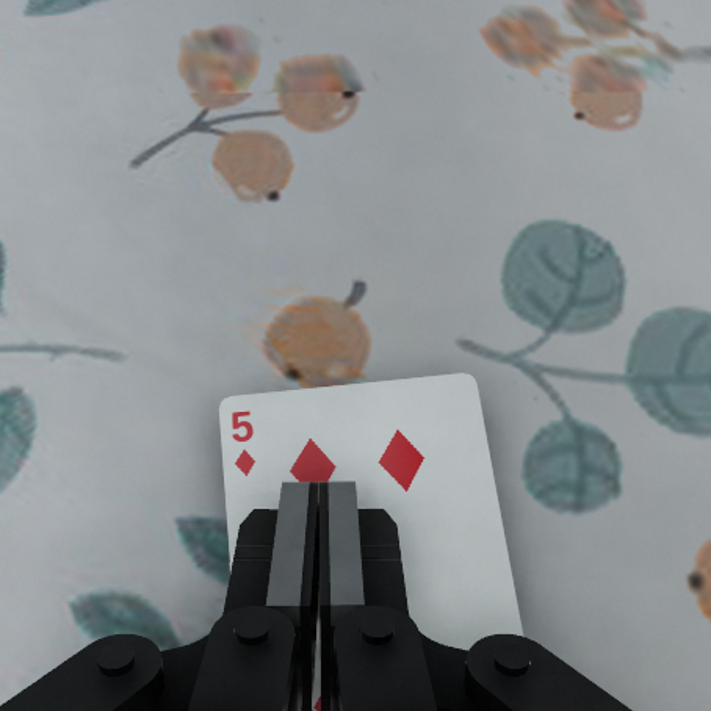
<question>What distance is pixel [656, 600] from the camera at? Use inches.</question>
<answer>That's 7 in.</answer>
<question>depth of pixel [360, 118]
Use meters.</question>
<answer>Close to 0.24 m.</answer>
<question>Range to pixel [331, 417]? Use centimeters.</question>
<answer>The depth is 20 cm.</answer>
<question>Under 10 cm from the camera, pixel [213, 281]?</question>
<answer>No</answer>
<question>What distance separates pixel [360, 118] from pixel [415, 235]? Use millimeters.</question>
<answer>About 38 mm, straight-line.</answer>
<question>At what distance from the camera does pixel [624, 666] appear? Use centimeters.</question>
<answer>It's 18 cm away.</answer>
